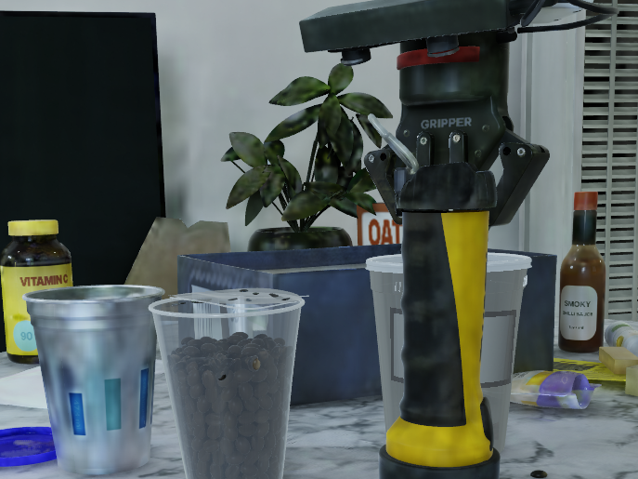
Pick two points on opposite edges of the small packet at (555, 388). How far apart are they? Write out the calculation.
Actual size ≈ 3.1 cm
Endpoints: (555, 408), (556, 371)
Apparent size = sqrt((556 - 555)^2 + (408 - 371)^2) = 37 px
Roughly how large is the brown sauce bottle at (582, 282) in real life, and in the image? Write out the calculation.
Actual size ≈ 15.8 cm
Endpoints: (580, 353), (585, 210)
Apparent size = sqrt((585 - 580)^2 + (353 - 210)^2) = 143 px
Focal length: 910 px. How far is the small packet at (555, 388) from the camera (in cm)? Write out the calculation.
Depth = focal length * actual size / apparent size = 910 * 3.1 / 37 = 76.2 cm
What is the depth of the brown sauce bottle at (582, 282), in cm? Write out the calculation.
Depth = focal length * actual size / apparent size = 910 * 15.8 / 143 = 100.5 cm
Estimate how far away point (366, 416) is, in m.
0.773
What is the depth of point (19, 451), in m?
0.678
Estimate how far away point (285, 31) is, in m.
1.807
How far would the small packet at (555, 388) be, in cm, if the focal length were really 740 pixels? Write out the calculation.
Depth = focal length * actual size / apparent size = 740 * 3.1 / 37 = 62.0 cm
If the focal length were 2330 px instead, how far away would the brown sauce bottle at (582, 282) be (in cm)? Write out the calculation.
Depth = focal length * actual size / apparent size = 2330 * 15.8 / 143 = 257.4 cm
